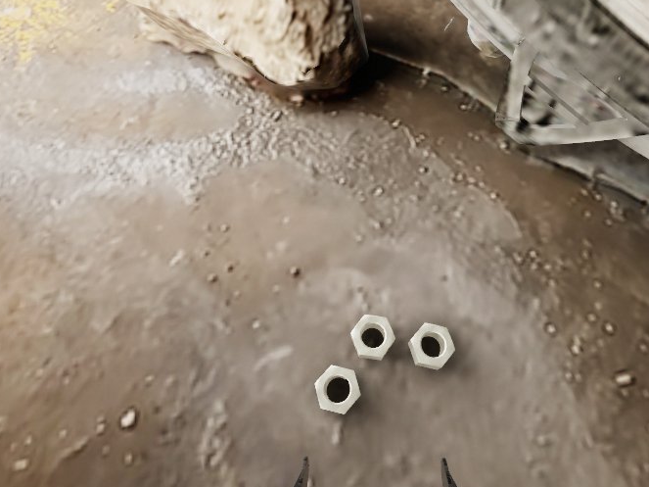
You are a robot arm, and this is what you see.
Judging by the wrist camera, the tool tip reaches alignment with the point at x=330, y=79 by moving up.
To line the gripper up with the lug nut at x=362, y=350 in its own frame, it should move 0.5 centimeters to the left and 4.4 centimeters down.
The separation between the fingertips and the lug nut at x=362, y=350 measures 10.7 centimeters.
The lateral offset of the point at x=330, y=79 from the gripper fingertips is 2.7 centimeters to the left.
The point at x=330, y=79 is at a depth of 27.4 centimeters.
